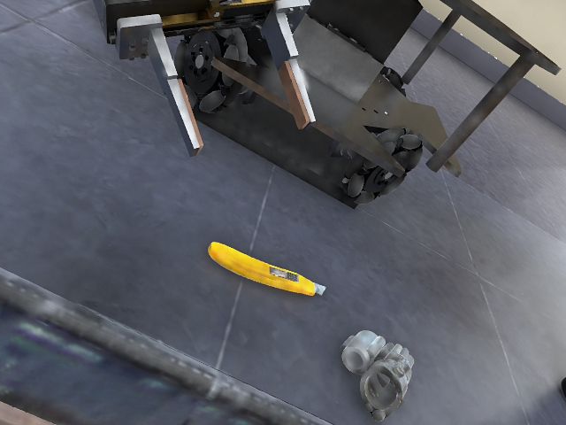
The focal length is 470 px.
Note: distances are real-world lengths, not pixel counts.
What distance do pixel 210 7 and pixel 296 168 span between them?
43.2 centimetres

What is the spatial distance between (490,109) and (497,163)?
973 millimetres

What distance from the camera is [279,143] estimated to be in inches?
29.30

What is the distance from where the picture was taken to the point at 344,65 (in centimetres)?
67.8

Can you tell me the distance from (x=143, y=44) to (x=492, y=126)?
1850 mm

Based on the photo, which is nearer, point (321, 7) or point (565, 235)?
point (321, 7)

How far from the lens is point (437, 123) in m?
0.872

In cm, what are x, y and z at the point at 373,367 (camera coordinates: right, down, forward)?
(8.7, 14.9, 45.8)

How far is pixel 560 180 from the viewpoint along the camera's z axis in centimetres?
180.9

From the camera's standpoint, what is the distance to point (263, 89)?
560mm

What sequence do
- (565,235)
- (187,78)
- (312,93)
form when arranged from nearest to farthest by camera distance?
(312,93)
(187,78)
(565,235)

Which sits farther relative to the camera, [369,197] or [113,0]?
[369,197]

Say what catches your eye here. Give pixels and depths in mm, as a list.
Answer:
- yellow utility knife (239, 263): 504 mm
- grey metal carburetor (380, 368): 454 mm

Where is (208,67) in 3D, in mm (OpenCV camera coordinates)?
(-102, -197, 642)

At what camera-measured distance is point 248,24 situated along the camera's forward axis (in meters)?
0.349

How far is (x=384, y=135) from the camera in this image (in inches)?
26.27

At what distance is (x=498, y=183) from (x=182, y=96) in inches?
47.98

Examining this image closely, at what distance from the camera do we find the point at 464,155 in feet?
4.449
